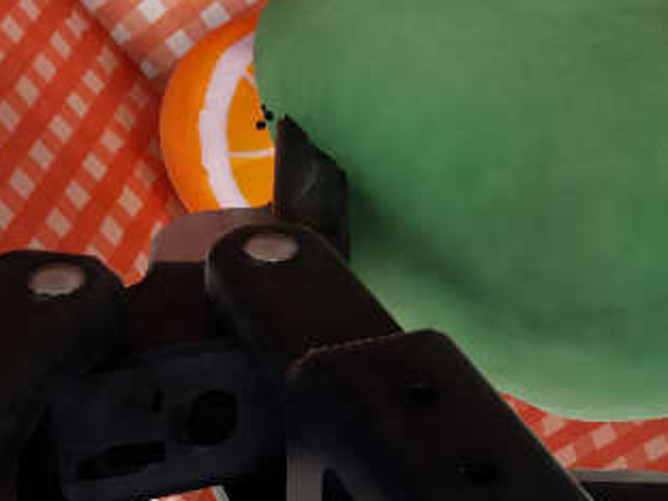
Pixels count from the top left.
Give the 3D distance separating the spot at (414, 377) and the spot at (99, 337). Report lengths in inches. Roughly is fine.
approximately 1 inch
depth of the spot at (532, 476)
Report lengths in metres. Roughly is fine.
approximately 0.09 metres
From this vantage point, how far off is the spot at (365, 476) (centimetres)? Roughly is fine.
approximately 9 centimetres
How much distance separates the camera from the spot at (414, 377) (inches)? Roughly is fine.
approximately 4 inches
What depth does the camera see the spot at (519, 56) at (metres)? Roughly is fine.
approximately 0.14 metres
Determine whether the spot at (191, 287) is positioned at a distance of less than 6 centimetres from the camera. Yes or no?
no
